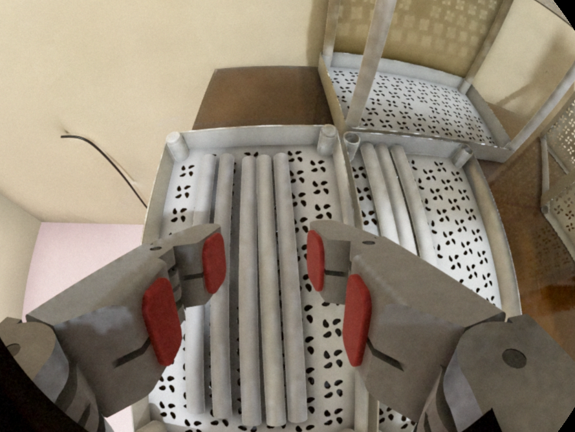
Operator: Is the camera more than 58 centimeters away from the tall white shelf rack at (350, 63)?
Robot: Nope.
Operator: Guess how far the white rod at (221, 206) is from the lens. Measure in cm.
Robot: About 22.7 centimeters.
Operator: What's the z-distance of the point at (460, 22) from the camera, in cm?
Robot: About 25.3 centimeters.
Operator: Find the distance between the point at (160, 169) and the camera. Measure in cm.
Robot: About 23.2 centimeters.
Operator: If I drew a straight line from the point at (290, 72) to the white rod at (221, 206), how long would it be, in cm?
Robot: About 27.3 centimeters.
